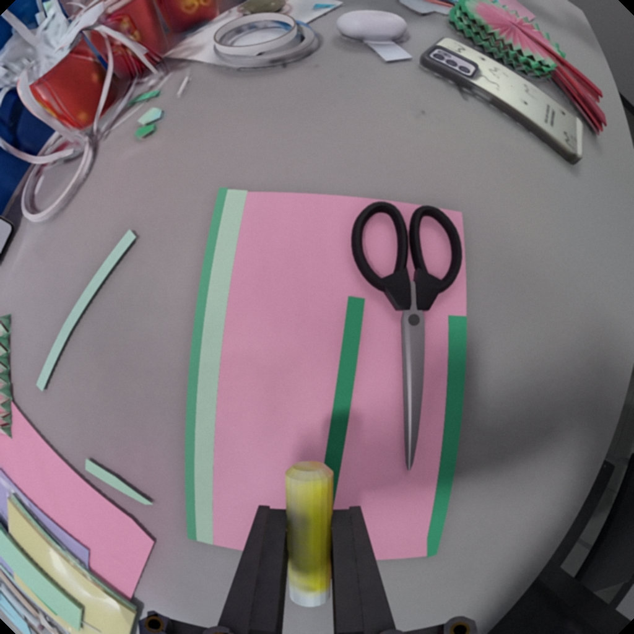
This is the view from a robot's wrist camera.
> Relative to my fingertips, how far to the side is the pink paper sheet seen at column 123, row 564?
Left 133 mm.
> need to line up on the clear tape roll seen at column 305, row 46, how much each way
Left 6 mm, up 288 mm.
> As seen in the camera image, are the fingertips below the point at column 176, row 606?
No.
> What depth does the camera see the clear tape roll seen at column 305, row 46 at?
175 mm.
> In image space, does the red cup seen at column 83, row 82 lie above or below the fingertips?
Above.
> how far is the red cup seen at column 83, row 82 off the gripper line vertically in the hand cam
Up 271 mm.
